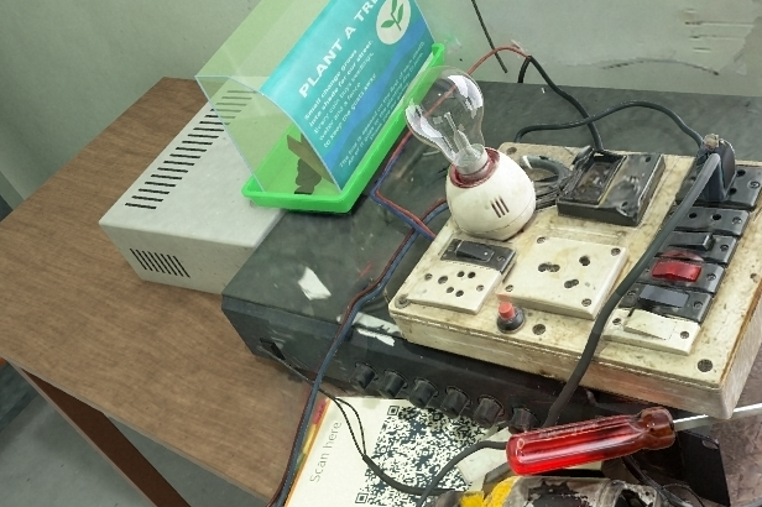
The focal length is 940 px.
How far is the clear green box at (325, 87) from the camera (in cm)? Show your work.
True size ≈ 18.9 cm
Endpoints: (246, 18), (392, 145)
Apparent size = √((392 − 246)² + (145 − 18)²) = 194 px
Distance from the camera = focal length × true size ÷ apparent size = 940 × 18.9 ÷ 194 = 91.6 cm
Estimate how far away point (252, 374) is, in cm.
93.9
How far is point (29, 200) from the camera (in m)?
1.338
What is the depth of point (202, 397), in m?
0.938
